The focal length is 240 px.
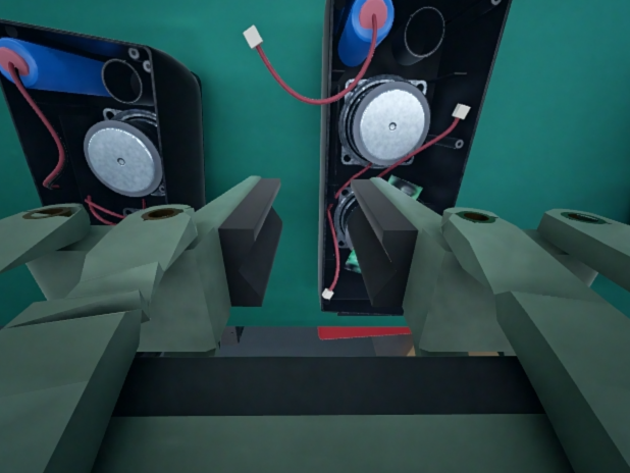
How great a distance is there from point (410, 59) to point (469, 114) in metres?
0.05

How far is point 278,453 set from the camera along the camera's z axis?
0.63 inches

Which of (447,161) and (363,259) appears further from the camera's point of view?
(447,161)

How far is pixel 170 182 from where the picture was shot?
16.2 cm

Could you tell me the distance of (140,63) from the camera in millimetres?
181

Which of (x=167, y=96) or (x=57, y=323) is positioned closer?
(x=57, y=323)

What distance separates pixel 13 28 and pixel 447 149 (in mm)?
262

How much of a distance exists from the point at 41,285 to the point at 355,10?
0.16 metres

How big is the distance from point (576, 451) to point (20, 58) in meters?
0.22

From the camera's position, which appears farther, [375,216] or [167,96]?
[167,96]

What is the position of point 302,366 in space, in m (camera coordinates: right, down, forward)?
(-0.001, 0.012, 0.022)

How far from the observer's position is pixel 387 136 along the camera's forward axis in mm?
170

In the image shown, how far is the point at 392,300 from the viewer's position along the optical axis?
0.198 feet

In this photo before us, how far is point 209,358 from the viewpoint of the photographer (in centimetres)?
2.2

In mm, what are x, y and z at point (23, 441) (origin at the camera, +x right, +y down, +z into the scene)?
(-15, 11, 13)

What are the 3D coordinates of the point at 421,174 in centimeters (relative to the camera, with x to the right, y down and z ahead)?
(9.3, -5.3, 21.2)

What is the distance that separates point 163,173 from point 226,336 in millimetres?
838

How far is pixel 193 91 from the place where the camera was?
0.17m

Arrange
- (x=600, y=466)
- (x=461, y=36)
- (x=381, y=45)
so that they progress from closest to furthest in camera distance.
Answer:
(x=600, y=466) < (x=461, y=36) < (x=381, y=45)

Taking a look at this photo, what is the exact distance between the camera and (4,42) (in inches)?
4.89

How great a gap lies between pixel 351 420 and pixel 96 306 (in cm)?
2.4

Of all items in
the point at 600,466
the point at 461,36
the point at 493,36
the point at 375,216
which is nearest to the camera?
the point at 600,466

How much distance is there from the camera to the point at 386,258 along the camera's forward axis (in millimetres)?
63
